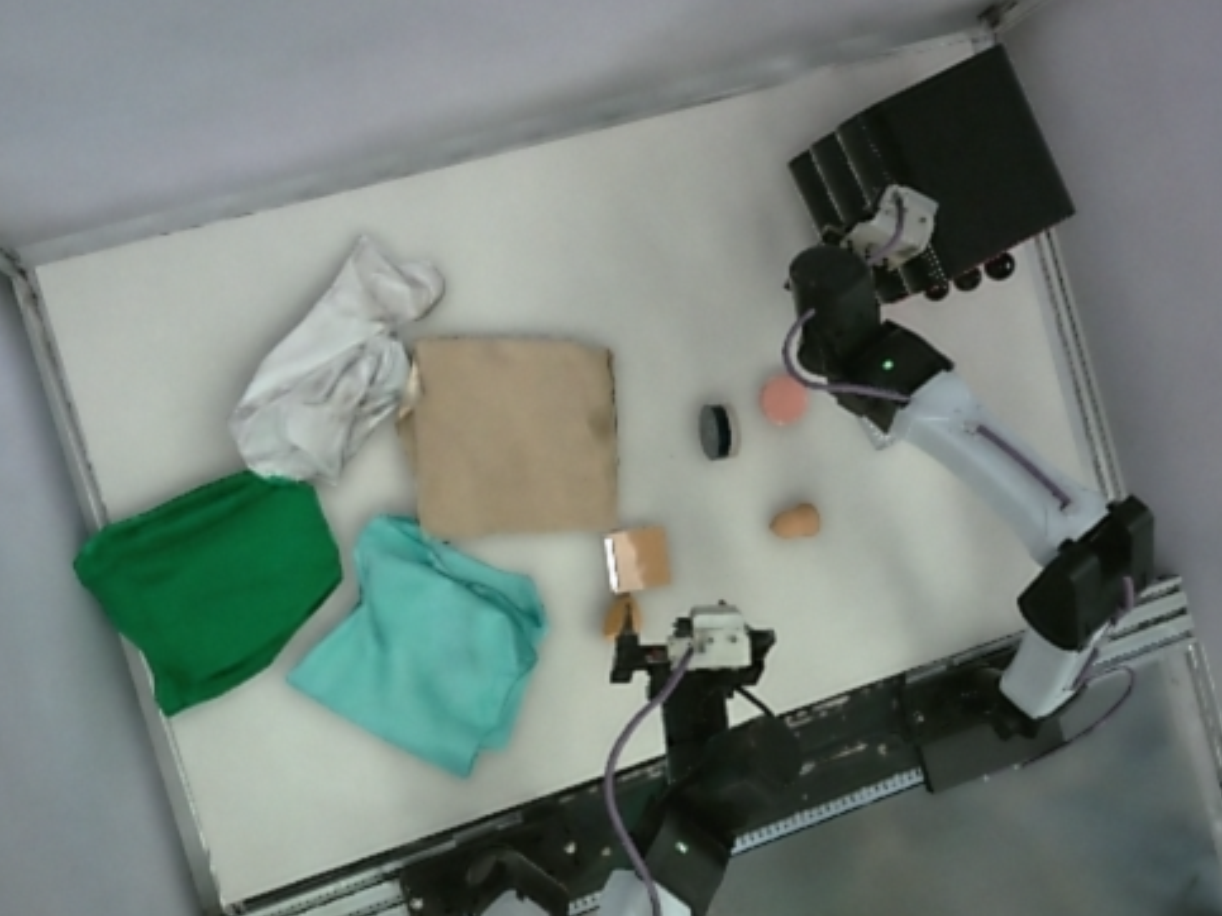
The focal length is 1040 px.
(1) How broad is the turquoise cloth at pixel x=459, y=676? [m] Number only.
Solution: 0.212
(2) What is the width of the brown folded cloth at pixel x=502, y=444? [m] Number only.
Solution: 0.240
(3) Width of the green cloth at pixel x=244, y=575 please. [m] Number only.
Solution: 0.237
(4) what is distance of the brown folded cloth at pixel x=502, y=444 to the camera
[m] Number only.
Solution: 1.133
